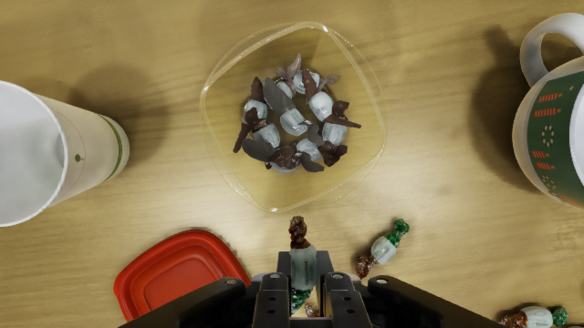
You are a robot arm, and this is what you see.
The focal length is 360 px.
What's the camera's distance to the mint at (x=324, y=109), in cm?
~29.2 centimetres
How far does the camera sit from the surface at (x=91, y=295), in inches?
~12.9 inches
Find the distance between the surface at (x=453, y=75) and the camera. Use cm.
~30.7 centimetres
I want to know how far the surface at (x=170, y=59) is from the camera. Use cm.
~31.1 centimetres
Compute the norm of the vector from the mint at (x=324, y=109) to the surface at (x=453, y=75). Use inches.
~4.6 inches
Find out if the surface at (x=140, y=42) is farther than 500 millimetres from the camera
no
